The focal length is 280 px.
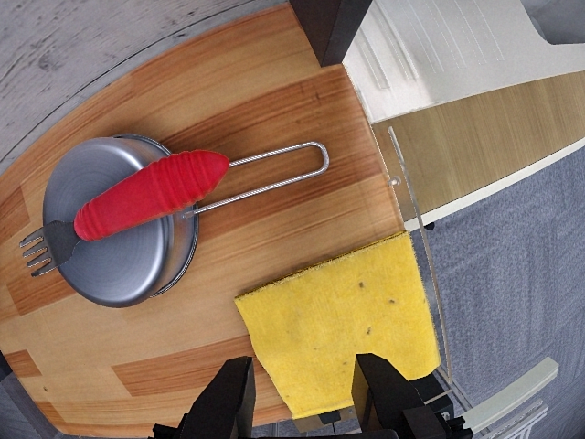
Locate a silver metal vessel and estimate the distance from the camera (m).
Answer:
(101,276), 0.121 m

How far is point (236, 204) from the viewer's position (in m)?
0.146

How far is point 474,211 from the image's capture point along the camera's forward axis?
75.9 cm

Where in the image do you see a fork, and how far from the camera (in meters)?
[181,177], 0.107 meters

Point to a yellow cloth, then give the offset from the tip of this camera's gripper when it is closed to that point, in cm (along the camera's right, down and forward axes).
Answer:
(292, 332), offset (-0.6, -0.4, 4.6)

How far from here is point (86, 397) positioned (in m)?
0.168

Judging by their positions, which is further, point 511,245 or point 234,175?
point 511,245

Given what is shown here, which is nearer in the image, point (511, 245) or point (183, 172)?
point (183, 172)

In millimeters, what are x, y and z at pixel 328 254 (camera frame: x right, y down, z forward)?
(19, 19, 151)

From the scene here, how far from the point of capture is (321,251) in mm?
150

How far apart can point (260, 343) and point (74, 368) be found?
0.170m

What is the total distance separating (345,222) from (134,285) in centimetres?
11.3

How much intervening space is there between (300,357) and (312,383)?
0.024 meters

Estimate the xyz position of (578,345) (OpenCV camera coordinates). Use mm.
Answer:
(1572, 692, 882)

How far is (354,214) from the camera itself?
5.81 inches

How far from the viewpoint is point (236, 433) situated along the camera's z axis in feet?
0.215

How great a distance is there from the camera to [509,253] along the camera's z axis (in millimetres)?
784

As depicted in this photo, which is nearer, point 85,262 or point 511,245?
point 85,262

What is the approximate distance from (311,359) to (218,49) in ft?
0.604

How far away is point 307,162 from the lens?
0.143 meters
